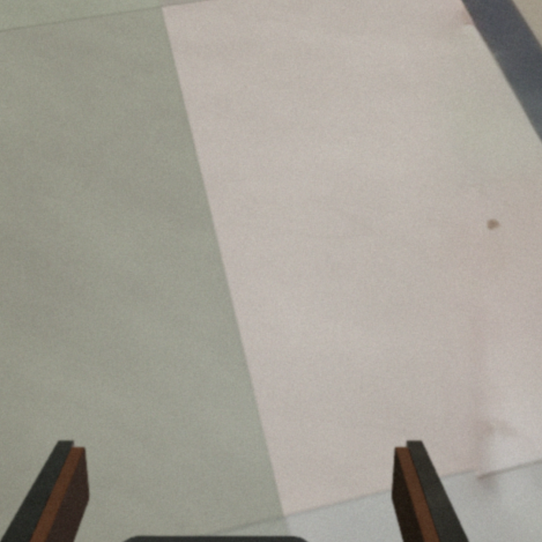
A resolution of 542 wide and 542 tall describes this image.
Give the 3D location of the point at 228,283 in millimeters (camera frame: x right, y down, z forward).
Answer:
(-40, 12, 668)

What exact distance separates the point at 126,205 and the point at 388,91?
1.054 feet

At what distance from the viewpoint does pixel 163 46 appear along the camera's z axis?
0.824 meters

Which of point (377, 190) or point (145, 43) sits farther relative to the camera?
point (145, 43)

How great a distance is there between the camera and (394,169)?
2.424 feet

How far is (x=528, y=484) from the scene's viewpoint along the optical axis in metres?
0.580

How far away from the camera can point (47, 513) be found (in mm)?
147

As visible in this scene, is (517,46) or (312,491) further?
(517,46)

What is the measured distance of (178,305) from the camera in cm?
65.5

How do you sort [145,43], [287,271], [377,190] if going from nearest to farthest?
[287,271] → [377,190] → [145,43]

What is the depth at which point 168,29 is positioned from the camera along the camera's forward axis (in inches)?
33.02

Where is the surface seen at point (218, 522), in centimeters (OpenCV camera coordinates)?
(-4.1, 19.8, 56.1)

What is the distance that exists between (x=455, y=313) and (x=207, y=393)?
23.9 centimetres

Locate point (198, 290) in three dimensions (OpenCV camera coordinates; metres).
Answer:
(-0.068, 0.018, 0.663)

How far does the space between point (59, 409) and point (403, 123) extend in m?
0.461

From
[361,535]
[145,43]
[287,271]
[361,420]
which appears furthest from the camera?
[145,43]

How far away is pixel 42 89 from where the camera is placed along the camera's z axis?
2.582 ft

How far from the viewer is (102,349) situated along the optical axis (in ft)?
2.073

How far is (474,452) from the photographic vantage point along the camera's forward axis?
59.2 cm

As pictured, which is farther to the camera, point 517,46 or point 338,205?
point 517,46

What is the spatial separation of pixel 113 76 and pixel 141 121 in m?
0.077

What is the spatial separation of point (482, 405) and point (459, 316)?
0.085m

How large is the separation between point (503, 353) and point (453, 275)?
8.6 cm
